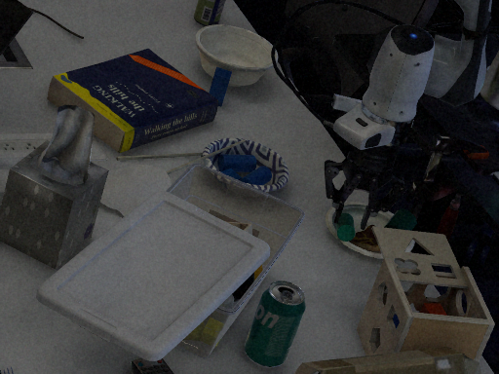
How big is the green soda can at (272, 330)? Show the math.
Real span ≈ 13.0 cm
Opposite edges: (260, 366), (290, 282)
Span in the image = √((290 − 260)² + (366 − 282)²) = 89 px
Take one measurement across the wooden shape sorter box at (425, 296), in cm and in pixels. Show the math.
Real span ≈ 17.3 cm
Opposite edges: (371, 290), (485, 303)
Span in the image = √((485 − 371)² + (303 − 290)²) = 115 px
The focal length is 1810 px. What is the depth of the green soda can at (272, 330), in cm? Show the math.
Depth = focal length × real span ÷ span in the image = 1810 × 13.0 ÷ 89 = 264.4 cm
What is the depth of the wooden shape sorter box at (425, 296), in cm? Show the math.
Depth = focal length × real span ÷ span in the image = 1810 × 17.3 ÷ 115 = 272.3 cm
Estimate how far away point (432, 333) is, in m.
2.622
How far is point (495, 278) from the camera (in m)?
4.419
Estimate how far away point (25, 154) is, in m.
2.880
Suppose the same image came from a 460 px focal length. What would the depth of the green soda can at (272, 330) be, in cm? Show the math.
Depth = focal length × real span ÷ span in the image = 460 × 13.0 ÷ 89 = 67.2 cm
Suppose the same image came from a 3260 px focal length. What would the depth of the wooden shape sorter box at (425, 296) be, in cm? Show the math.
Depth = focal length × real span ÷ span in the image = 3260 × 17.3 ÷ 115 = 490.4 cm
